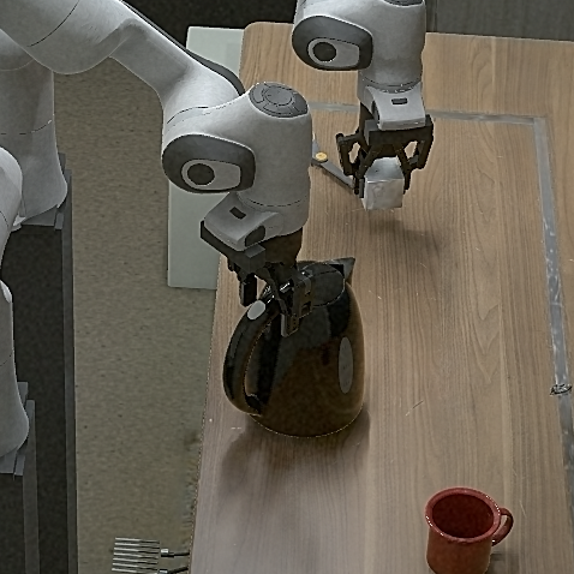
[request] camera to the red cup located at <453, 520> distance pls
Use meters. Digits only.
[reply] 3.12
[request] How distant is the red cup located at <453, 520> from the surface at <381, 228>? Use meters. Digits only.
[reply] 0.62
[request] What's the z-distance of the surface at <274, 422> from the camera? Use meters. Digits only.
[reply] 3.27
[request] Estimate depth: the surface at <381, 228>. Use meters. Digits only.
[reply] 3.61
